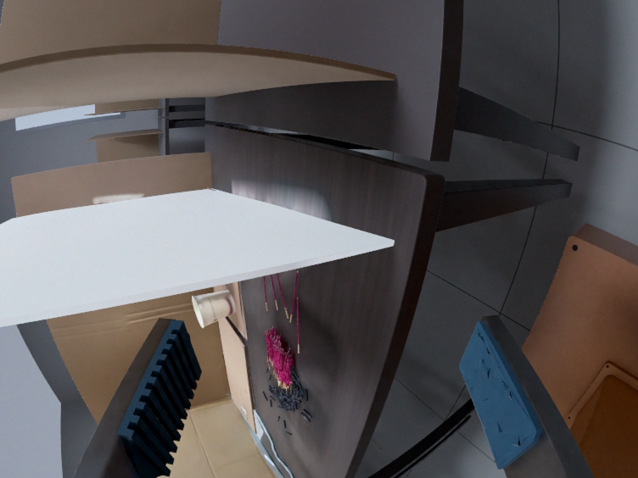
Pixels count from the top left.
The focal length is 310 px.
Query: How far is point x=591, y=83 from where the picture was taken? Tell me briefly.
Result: Approximately 19.7 inches.
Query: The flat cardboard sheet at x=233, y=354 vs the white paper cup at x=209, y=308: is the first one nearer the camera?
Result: no
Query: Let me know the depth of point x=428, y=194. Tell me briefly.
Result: That's 8.1 inches.
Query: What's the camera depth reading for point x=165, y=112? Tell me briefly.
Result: Roughly 60.8 inches from the viewpoint.
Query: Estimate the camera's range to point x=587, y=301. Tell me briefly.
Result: 17.0 inches.
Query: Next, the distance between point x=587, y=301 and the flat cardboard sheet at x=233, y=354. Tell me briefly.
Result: Around 32.8 inches.
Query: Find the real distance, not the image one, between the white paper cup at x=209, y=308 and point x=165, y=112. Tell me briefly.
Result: roughly 56.8 inches
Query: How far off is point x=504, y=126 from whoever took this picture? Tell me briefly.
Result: 11.7 inches.
